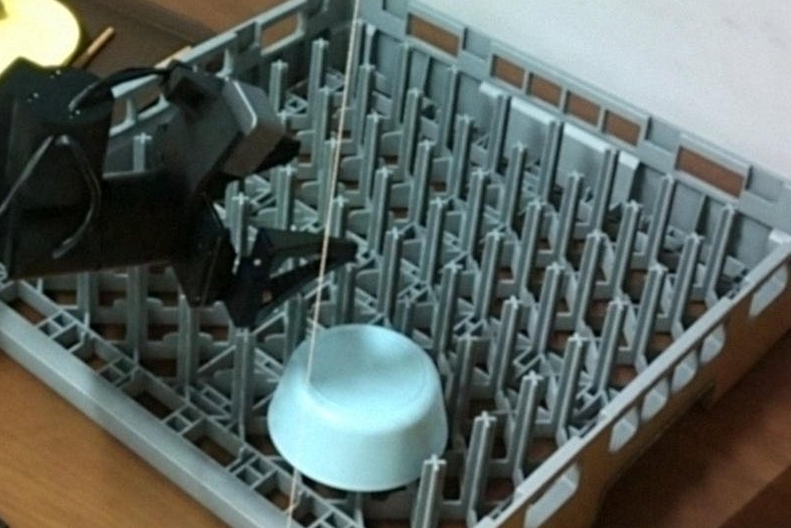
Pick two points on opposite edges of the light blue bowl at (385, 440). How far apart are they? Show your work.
Actual span: about 11.4 cm
Opposite edges: (269, 408), (444, 408)
Span in the image = 444 - 269 = 175 px
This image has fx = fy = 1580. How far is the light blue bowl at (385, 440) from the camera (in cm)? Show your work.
Depth = focal length * actual span / span in the image = 1580 * 11.4 / 175 = 102.9 cm
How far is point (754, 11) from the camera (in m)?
1.35
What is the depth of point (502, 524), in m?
0.92
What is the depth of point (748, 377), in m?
1.19
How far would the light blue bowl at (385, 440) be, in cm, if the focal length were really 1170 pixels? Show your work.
Depth = focal length * actual span / span in the image = 1170 * 11.4 / 175 = 76.2 cm
